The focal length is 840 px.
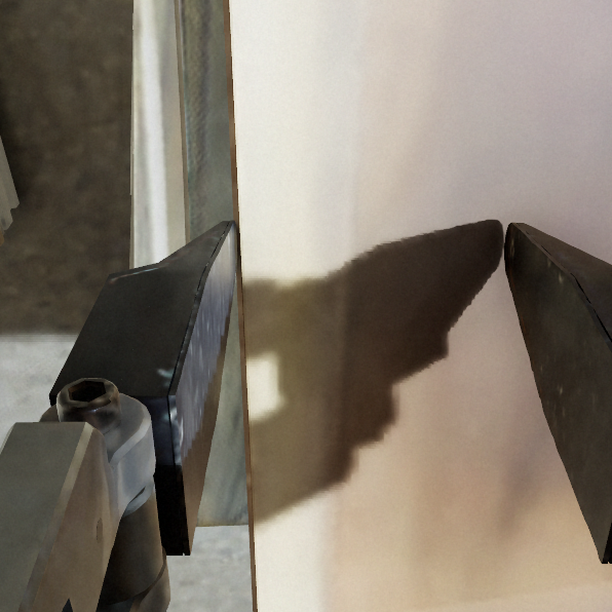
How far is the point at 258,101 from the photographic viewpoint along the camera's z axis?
0.12m

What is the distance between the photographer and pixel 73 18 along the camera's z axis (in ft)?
1.43

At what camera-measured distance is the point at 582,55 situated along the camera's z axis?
129 mm

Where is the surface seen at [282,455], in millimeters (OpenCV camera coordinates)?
(-4, 26, 143)

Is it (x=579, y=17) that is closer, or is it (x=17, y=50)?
(x=579, y=17)

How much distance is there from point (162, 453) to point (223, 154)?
102 mm

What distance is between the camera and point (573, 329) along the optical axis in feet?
0.32

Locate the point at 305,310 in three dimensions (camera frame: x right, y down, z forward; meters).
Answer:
(0.000, 0.001, 0.135)

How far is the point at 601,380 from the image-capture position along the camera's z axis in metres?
0.09

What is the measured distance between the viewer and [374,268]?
135 mm

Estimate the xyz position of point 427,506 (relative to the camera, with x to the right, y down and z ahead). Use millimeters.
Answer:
(22, 36, 152)

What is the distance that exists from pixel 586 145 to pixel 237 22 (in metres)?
0.06

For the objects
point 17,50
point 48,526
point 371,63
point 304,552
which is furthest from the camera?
point 17,50

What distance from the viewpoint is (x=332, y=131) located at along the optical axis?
12.7cm

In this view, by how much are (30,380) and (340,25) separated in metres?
0.41

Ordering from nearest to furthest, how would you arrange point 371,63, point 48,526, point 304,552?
point 48,526, point 371,63, point 304,552

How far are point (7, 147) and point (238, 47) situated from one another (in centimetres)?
36.2

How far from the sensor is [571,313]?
0.10 metres

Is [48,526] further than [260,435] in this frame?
No

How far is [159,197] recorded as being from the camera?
192 millimetres

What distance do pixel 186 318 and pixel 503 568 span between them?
9.8 cm

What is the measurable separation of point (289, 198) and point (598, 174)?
0.05 meters
